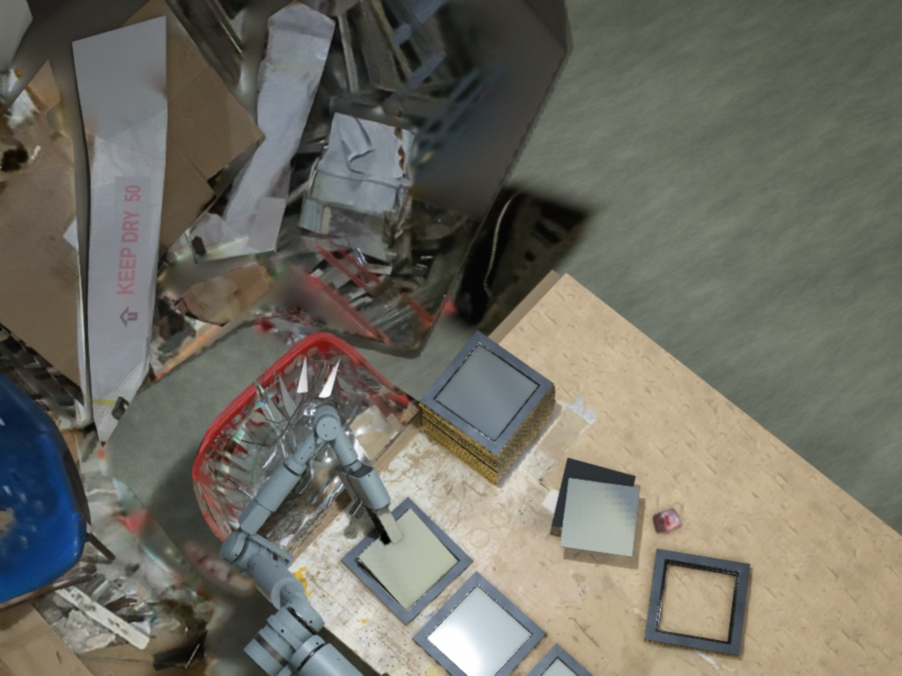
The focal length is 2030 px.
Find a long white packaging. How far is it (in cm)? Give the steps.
Pixel: (118, 232)
Edge pixels: (119, 28), (123, 413)
Span in the image = sqrt((123 - 119)**2 + (413 - 28)**2) = 385 px
True span ~ 112.3 cm
Distance from the camera = focal length * true span / span in the image = 2030 * 112.3 / 385 = 592.1 cm
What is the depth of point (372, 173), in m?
5.68
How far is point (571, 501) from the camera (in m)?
4.50
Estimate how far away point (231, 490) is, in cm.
487.7
